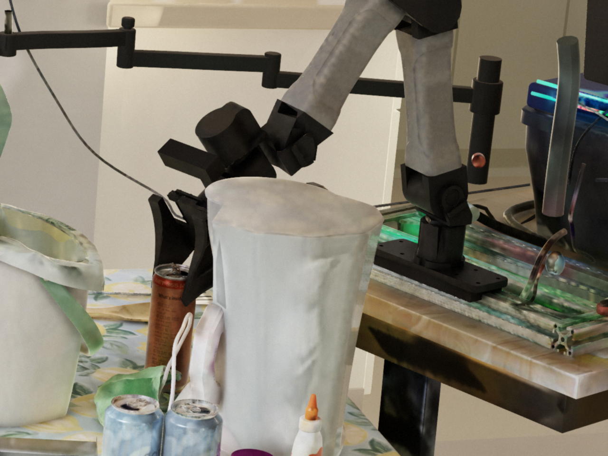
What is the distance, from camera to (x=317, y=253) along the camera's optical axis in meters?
2.800

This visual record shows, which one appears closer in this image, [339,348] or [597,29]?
[339,348]

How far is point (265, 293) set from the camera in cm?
282.3

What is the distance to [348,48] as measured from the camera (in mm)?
3134

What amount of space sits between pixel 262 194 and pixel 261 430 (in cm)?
27.7

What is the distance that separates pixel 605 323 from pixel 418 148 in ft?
1.103

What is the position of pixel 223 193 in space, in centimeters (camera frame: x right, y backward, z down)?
(-9.5, -290.6, -4.1)

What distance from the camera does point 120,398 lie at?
9.058 ft

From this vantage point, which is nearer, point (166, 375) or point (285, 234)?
point (285, 234)

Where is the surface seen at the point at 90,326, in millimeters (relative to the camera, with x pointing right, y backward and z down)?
(-253, -2933, 117)

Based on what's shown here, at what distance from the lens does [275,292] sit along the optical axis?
282.0 centimetres

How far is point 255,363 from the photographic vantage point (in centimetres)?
285.7

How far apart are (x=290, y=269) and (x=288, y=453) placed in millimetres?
229

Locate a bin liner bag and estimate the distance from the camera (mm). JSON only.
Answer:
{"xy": [46, 252], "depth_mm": 3081}

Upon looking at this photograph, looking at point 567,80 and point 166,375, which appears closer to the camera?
point 166,375

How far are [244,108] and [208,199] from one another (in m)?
0.211

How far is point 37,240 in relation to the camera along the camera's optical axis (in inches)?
121.73

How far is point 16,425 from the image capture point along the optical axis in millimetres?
2965
